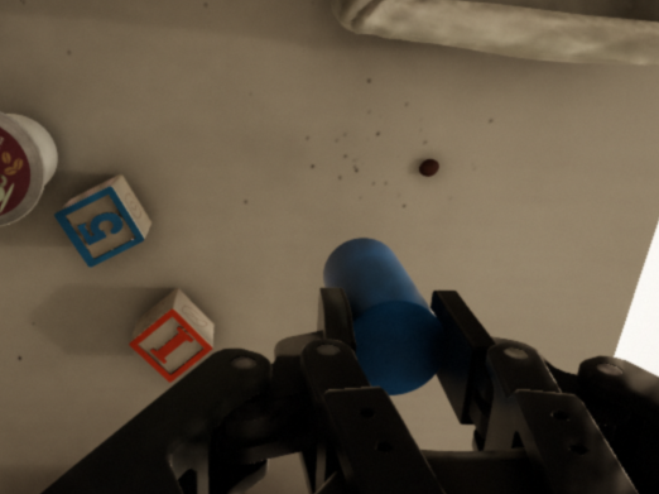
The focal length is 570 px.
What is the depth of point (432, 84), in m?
0.289
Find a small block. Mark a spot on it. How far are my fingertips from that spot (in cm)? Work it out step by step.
Where the fingertips would meet: pixel (384, 320), depth ≈ 17.2 cm
Small block: pixel (112, 219), depth ≈ 25.9 cm
Ahead = object depth − fingertip depth = 25.9 − 17.2 = 8.7 cm
Right of the fingertips ≈ -11.2 cm
Down from the fingertips ≈ -3.7 cm
Distance = √(ahead² + right² + down²) = √(8.7² + (-11.2)² + (-3.7)²) = 14.7 cm
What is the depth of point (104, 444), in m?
0.092
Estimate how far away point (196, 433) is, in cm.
9.8
